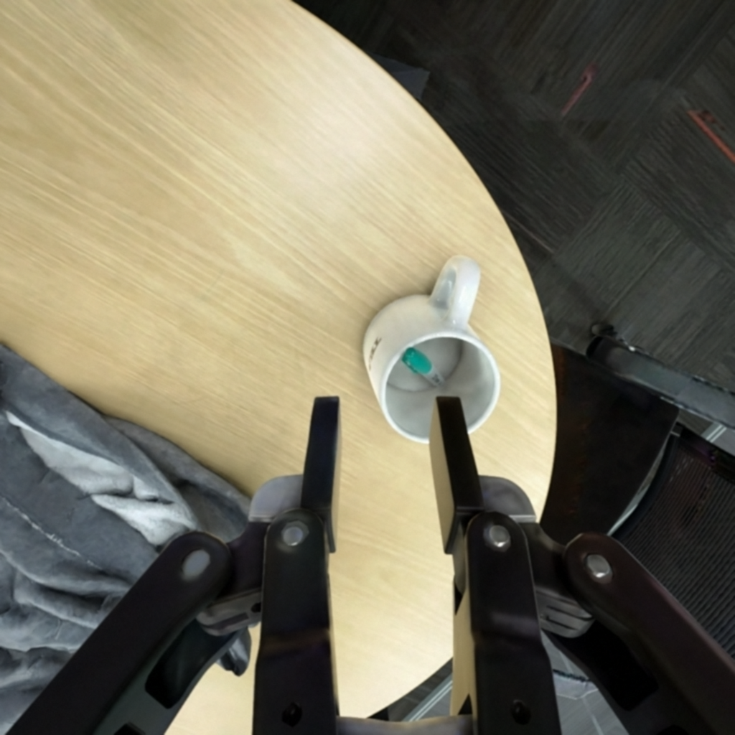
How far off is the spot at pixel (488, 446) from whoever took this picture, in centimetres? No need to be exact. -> Maybe 45 centimetres.
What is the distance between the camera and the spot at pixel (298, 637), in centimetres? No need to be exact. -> Close to 7 centimetres.
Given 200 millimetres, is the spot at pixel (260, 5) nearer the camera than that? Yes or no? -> no
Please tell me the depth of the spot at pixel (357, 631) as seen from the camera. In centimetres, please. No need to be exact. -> Its depth is about 53 centimetres.
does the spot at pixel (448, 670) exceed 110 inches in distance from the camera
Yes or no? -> no
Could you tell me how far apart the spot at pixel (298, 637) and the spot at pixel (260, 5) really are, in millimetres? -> My estimate is 391 millimetres.
